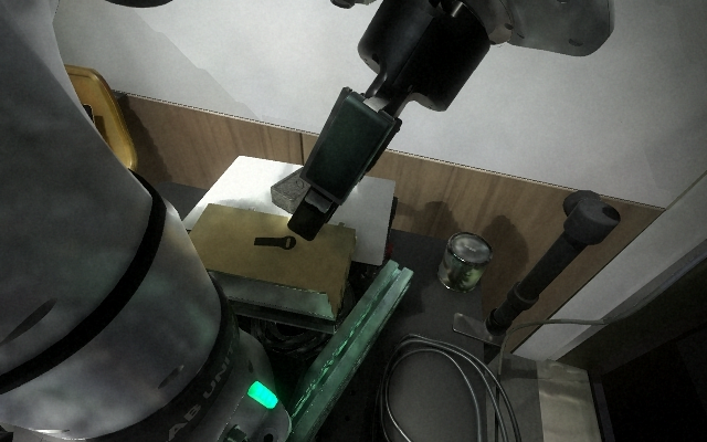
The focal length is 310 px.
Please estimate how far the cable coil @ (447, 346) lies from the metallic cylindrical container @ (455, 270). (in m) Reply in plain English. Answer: About 0.103 m apart.
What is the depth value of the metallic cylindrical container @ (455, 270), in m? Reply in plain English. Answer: Somewhere near 0.441 m.
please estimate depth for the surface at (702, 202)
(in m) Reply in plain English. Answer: I'd say 0.700 m.
